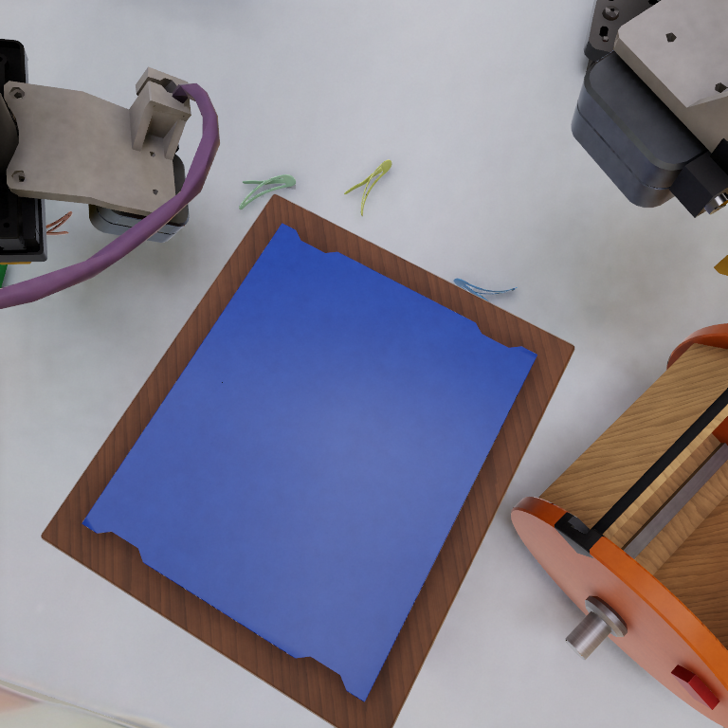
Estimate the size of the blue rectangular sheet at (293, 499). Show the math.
Actual span ≈ 13.0 cm
Edge pixels: (222, 613), (422, 295)
Apparent span = √((422 − 222)² + (613 − 295)²) = 376 px
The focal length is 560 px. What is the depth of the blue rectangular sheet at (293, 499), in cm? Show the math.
Depth = focal length × actual span ÷ apparent span = 560 × 13.0 ÷ 376 = 19.4 cm
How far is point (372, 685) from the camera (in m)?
0.175
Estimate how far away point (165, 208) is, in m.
0.191
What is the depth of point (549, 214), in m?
0.401
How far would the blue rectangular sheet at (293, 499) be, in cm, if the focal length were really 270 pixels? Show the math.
Depth = focal length × actual span ÷ apparent span = 270 × 13.0 ÷ 376 = 9.3 cm
